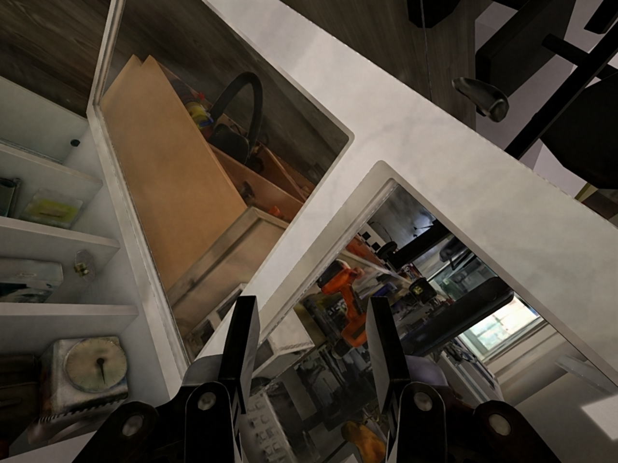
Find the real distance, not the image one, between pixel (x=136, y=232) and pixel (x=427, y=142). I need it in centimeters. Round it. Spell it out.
Sixty-four centimetres
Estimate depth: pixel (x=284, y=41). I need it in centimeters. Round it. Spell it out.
Thirty-four centimetres
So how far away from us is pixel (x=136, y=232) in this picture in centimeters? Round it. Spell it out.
Sixty-five centimetres
